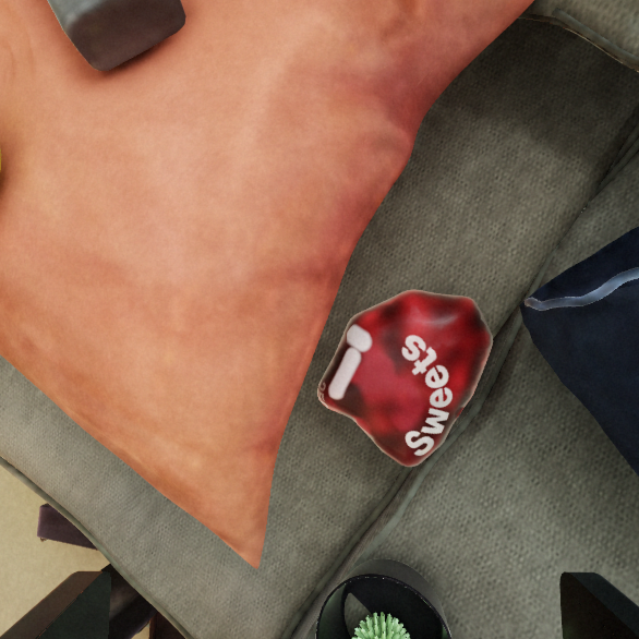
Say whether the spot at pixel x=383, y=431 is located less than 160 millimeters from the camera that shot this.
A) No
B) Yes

A

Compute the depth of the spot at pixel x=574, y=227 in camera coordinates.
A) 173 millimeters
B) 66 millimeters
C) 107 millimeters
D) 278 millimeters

D

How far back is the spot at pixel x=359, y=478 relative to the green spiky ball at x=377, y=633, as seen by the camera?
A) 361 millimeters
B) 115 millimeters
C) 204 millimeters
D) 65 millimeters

D

